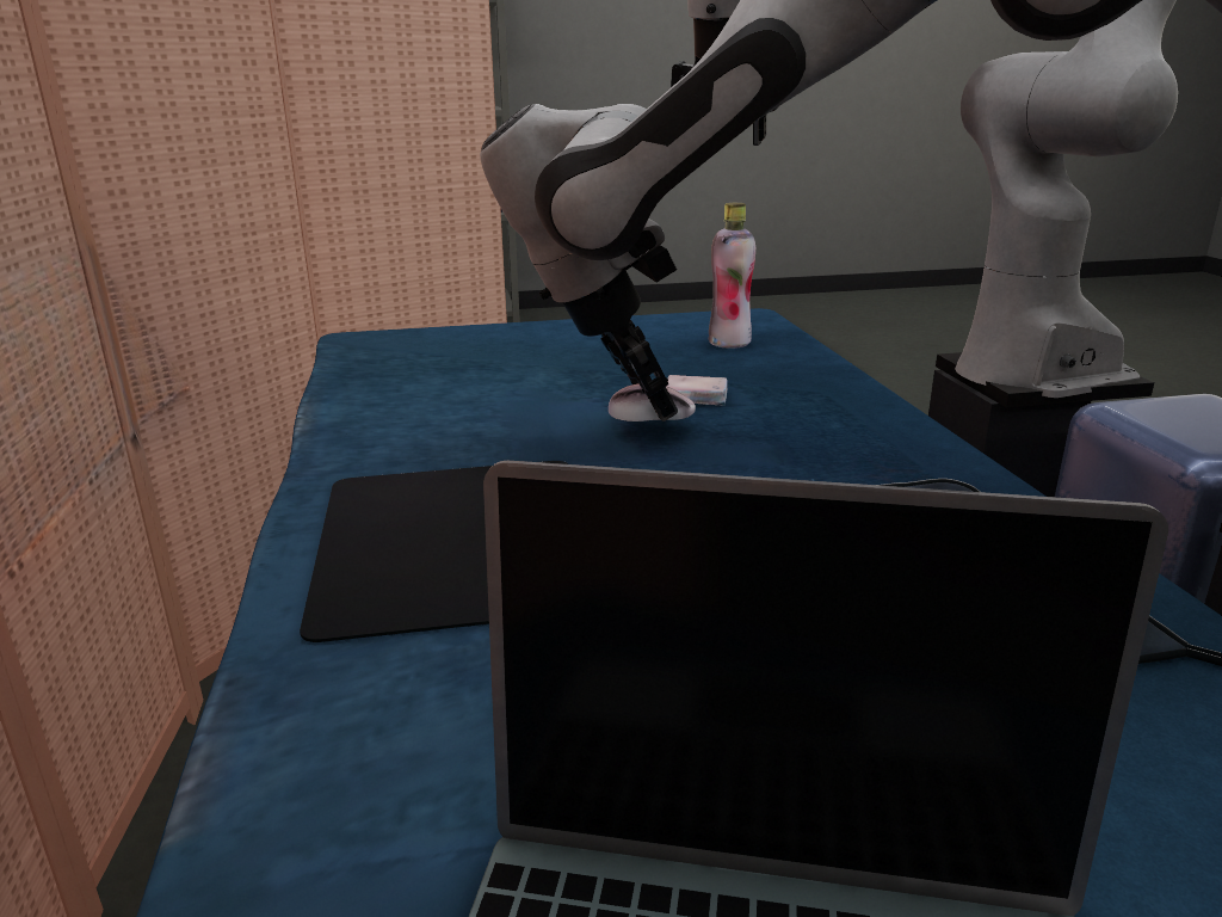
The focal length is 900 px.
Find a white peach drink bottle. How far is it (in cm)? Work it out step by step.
Position in the image: (738, 327)
Endpoints: (729, 348), (734, 221)
Apparent size = sqrt((734 - 729)^2 + (348 - 221)^2) = 127 px
True size: about 18.3 cm
Depth = focal length * true size / apparent size = 900 * 18.3 / 127 = 129.7 cm
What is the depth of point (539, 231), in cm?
88.3
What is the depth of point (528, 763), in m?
0.458
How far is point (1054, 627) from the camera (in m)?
0.385
